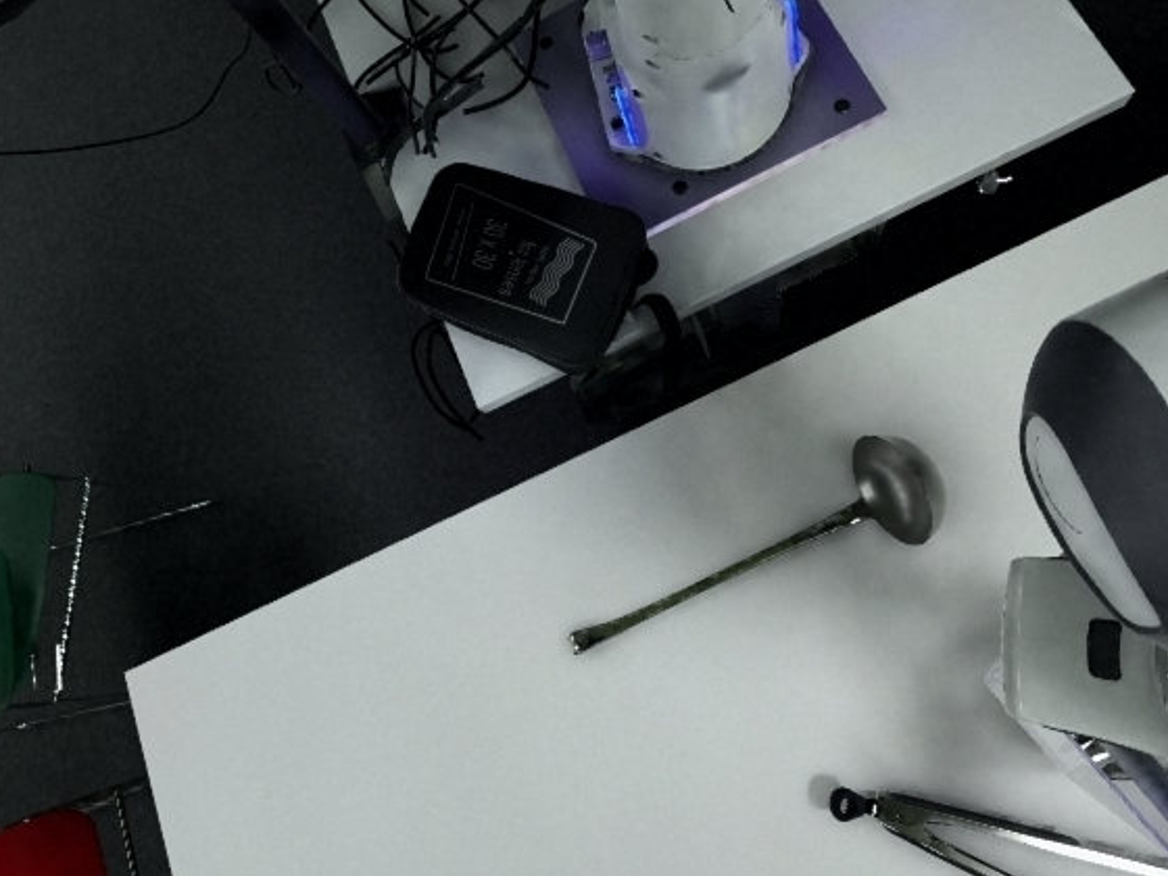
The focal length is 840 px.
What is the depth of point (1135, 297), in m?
0.25
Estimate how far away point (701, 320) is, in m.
1.20
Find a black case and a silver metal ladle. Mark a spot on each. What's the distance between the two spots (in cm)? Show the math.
Black case: at (555, 272), depth: about 70.2 cm
Silver metal ladle: at (908, 489), depth: about 66.5 cm
Gap in the image plane: about 33.1 cm
Depth gap = 70.2 - 66.5 = 3.7 cm
Distance = sqrt(gap in the image plane^2 + depth gap^2) = sqrt(33.1^2 + 3.7^2) = 33.3 cm
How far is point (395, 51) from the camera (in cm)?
87.3
